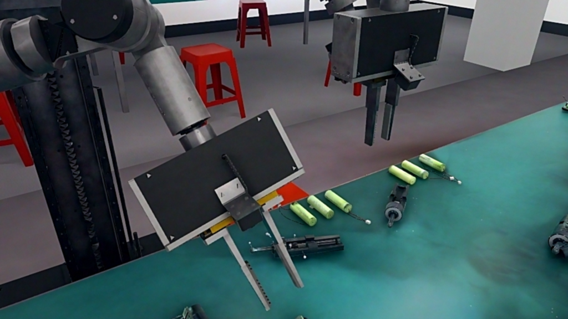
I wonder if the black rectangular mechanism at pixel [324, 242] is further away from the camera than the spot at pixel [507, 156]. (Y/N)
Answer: N
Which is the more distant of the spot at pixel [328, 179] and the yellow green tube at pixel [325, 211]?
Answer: The spot at pixel [328, 179]
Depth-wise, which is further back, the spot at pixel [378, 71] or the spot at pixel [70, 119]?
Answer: The spot at pixel [70, 119]
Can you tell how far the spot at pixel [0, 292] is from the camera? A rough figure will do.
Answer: 1.05 m
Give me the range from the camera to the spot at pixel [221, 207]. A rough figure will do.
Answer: 0.41 m
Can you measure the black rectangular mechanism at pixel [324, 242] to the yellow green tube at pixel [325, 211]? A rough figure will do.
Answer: 0.07 m
